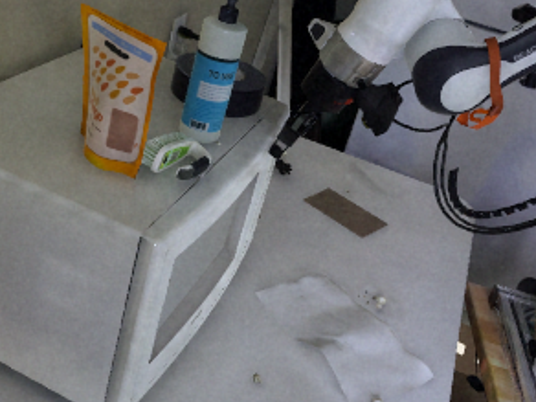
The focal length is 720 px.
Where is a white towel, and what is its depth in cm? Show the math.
Pixel: (301, 309)
Edges: (299, 280), (396, 394)
Size in pixels = √((396 − 299)² + (394 − 280)²) = 150 px
True size ≈ 26.5 cm
Depth = focal length × true size ÷ size in pixels = 720 × 26.5 ÷ 150 = 127.2 cm
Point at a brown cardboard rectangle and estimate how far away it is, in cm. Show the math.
Pixel: (347, 217)
Edges: (315, 194), (375, 231)
Size in pixels = √((375 − 315)² + (231 − 194)²) = 70 px
True size ≈ 15.6 cm
Depth = focal length × true size ÷ size in pixels = 720 × 15.6 ÷ 70 = 160.5 cm
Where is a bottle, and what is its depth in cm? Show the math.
Pixel: (212, 112)
Edges: (191, 75), (232, 85)
Size in pixels = √((232 − 191)² + (85 − 75)²) = 42 px
True size ≈ 6.1 cm
Depth = focal length × true size ÷ size in pixels = 720 × 6.1 ÷ 42 = 104.6 cm
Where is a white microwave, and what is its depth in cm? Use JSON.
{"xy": [37, 276], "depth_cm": 89.6}
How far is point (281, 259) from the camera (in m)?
1.377
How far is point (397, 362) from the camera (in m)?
1.178
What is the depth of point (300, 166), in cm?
174.7
